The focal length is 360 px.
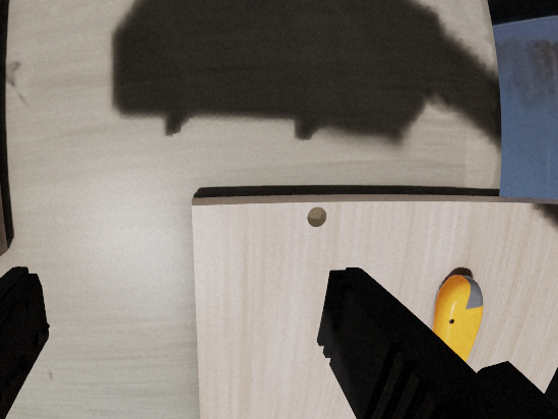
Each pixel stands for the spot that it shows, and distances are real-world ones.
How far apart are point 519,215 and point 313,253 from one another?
0.148 meters

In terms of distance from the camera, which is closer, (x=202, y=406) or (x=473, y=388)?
(x=473, y=388)

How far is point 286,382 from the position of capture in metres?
0.191

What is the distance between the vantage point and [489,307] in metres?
0.216

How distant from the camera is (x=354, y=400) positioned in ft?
0.171

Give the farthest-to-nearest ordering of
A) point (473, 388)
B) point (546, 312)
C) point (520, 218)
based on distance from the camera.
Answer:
point (546, 312), point (520, 218), point (473, 388)

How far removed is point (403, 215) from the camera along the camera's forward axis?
0.589ft

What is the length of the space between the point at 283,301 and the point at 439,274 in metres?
0.095

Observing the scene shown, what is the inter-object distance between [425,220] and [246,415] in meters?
0.151

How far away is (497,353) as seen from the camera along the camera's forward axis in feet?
0.770

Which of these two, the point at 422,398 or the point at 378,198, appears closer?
the point at 422,398

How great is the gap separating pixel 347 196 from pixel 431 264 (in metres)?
0.065

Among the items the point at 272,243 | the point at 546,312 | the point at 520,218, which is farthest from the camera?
the point at 546,312

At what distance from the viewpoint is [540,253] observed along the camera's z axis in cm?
21.8

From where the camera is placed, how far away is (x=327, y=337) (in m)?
0.066

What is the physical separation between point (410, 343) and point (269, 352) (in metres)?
0.151

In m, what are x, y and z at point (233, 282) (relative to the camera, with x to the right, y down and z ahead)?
(-0.021, 0.034, 0.167)

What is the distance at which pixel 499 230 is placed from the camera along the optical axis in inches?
7.90

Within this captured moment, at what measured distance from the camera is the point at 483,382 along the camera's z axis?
0.103ft

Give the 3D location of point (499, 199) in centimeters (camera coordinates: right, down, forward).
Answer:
(14.3, -0.9, 20.4)

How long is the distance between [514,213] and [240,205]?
176mm

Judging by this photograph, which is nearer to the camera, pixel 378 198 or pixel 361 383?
pixel 361 383

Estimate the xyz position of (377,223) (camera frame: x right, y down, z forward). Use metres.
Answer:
(0.050, 0.006, 0.177)
